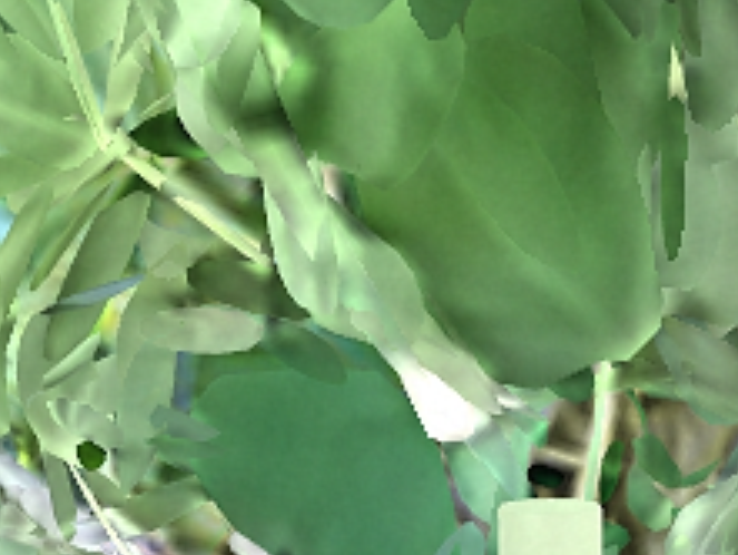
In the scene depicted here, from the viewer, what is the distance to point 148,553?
145mm

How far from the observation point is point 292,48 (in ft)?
0.416

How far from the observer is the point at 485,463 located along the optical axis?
134 millimetres

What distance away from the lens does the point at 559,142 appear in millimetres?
102

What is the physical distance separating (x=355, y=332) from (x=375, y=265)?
0.040ft

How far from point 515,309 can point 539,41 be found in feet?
0.135

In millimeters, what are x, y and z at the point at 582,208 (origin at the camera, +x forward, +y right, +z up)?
(107, 33, 11)

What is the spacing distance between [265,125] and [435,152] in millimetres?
27

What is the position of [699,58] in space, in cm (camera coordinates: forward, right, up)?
(10.3, 5.2, 3.6)

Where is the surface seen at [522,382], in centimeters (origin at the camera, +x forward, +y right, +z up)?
(11.1, 2.4, -1.7)

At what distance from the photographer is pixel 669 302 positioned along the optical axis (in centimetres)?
12.0

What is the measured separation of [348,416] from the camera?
0.458 ft

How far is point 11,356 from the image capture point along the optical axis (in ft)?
0.448

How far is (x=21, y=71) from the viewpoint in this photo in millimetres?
119

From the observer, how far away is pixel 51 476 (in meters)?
0.134
